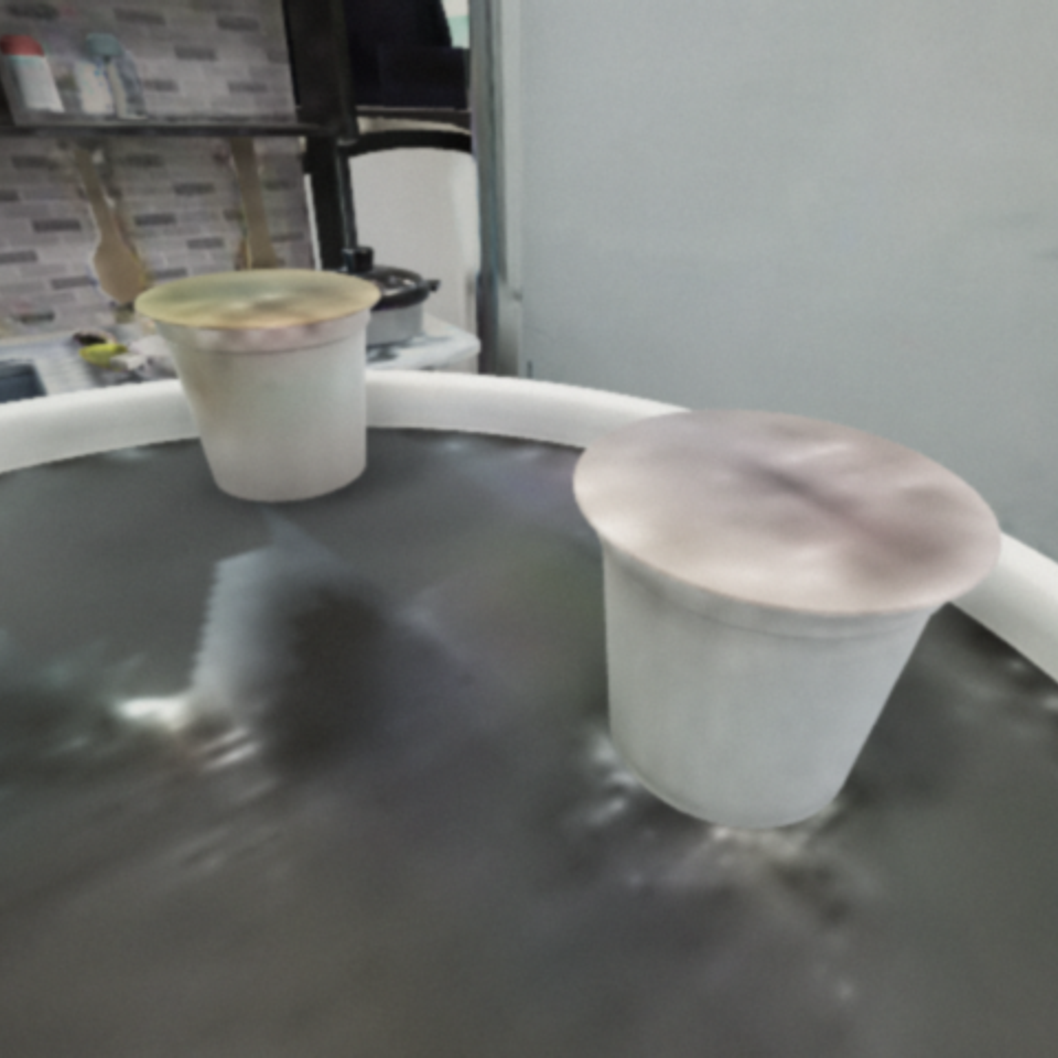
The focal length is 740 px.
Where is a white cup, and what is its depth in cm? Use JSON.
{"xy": [274, 430], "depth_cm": 16.0}
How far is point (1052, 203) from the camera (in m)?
0.723
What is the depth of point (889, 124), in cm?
78.5
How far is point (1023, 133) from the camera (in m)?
0.717
